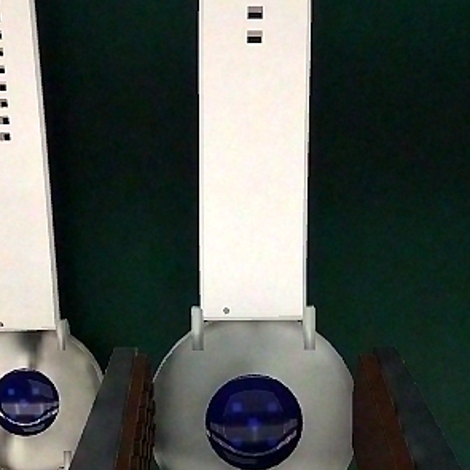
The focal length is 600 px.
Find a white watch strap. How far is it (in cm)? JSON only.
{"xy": [255, 105], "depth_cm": 11.6}
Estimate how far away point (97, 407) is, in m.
0.10
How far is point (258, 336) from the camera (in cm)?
12.2
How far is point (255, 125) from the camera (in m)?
0.12
